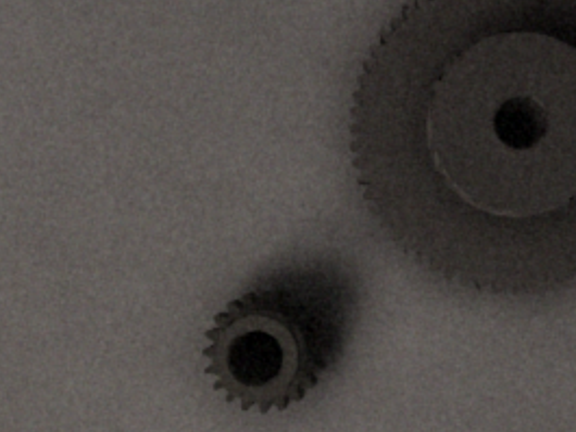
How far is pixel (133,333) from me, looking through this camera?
~227 mm.
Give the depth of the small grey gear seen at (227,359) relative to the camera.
~204 mm.
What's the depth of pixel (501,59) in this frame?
~201 mm.
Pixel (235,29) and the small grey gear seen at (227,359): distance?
~66 mm.
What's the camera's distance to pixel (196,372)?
~226 mm.
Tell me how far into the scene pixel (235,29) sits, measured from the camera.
~227 mm.
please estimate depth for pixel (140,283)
~227 mm.
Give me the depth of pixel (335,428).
~223 mm.
